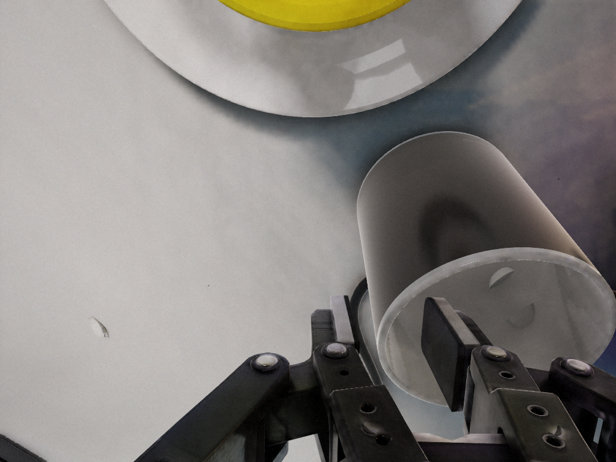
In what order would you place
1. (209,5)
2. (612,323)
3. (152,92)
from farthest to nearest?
(152,92)
(209,5)
(612,323)

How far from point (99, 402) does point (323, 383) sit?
0.34m

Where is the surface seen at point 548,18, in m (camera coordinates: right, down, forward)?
(0.106, -0.094, 0.197)

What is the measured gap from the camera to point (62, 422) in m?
0.39

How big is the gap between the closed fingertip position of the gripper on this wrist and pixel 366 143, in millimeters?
104

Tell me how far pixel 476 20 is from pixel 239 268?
7.37 inches

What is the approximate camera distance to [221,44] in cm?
19.6

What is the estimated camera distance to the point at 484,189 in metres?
0.18

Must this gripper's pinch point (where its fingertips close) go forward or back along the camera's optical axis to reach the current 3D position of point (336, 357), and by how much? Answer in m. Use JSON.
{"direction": "back", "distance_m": 0.051}

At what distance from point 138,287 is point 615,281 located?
0.31m

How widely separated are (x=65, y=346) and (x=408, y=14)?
31.7 cm

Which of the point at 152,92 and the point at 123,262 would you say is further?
the point at 123,262

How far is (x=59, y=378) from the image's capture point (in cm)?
35.2

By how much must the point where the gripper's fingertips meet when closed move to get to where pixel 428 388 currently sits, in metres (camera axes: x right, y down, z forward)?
(0.024, 0.036, 0.030)

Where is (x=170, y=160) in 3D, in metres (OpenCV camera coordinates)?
(-0.074, -0.038, 0.240)

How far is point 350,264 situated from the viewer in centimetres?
28.1

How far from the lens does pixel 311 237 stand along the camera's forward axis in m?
0.27

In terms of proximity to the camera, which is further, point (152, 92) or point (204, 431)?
point (152, 92)

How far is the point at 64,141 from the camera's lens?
9.20 inches

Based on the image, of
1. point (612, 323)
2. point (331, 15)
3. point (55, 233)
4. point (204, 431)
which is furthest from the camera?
point (55, 233)

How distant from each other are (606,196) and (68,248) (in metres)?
0.32

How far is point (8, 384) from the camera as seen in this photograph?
1.174ft

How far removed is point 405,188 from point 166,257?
15.9cm

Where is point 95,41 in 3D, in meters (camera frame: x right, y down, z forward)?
(-0.097, -0.087, 0.205)

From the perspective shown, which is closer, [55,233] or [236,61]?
[236,61]

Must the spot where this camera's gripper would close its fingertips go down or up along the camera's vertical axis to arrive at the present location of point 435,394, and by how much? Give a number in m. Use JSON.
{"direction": "down", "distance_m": 0.038}

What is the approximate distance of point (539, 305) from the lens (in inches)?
8.18
